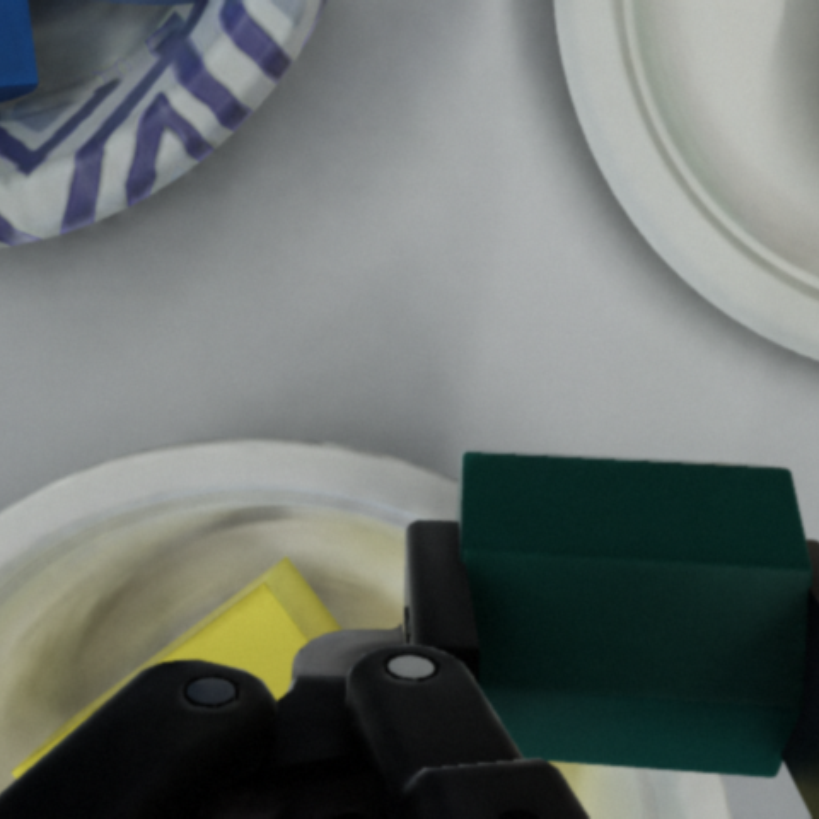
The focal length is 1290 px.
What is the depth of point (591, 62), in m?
0.23
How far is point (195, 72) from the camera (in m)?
0.21
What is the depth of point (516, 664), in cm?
14.9
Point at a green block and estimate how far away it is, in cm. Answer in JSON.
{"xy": [690, 667], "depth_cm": 14.7}
